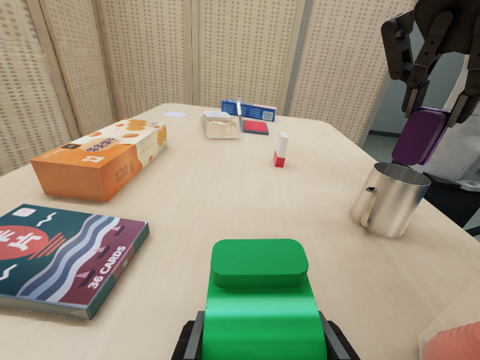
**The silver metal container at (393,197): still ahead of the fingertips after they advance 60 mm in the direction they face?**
Yes.

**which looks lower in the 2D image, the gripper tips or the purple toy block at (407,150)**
The gripper tips.

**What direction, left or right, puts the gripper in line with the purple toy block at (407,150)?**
right

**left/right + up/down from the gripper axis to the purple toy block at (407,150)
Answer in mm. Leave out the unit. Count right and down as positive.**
(182, -125)

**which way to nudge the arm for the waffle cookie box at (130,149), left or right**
left

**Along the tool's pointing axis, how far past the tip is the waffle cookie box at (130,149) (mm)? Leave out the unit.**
193

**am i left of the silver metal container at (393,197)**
Yes.

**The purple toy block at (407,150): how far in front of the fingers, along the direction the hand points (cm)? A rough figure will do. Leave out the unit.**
11

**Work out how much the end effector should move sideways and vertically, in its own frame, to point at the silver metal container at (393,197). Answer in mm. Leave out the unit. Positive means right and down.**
(178, -68)

